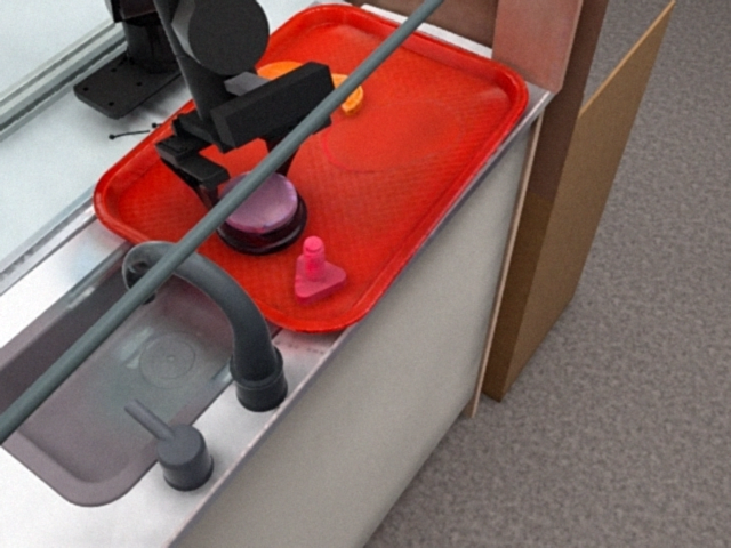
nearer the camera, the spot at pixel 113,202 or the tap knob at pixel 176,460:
the tap knob at pixel 176,460
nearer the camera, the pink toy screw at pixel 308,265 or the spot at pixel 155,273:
the spot at pixel 155,273
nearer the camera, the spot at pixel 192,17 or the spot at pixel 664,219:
the spot at pixel 192,17
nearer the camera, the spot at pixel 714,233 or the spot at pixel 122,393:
the spot at pixel 122,393
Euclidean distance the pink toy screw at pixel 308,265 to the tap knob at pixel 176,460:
0.199 m
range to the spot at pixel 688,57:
2.112 m
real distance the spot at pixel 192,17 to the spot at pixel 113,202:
0.286 m
